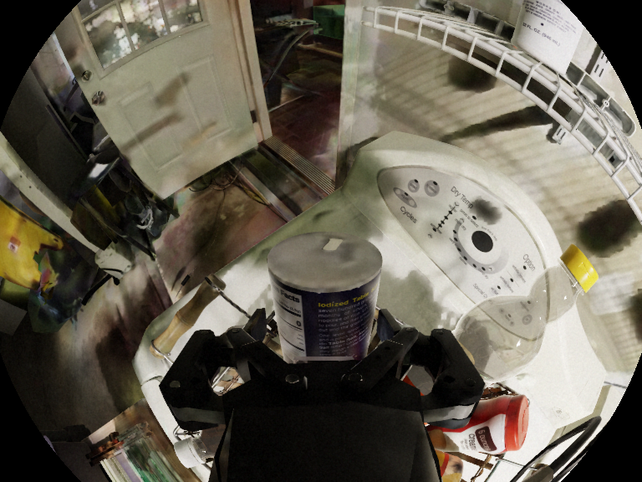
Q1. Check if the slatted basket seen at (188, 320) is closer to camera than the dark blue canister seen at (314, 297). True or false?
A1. False

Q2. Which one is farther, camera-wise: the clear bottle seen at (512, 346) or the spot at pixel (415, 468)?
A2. clear bottle seen at (512, 346)

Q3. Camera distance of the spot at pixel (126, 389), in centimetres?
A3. 90.7

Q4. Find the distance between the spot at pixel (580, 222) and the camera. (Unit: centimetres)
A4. 28.7

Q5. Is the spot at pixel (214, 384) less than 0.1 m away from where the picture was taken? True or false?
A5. False

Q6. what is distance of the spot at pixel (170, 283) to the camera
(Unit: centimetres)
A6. 125.8

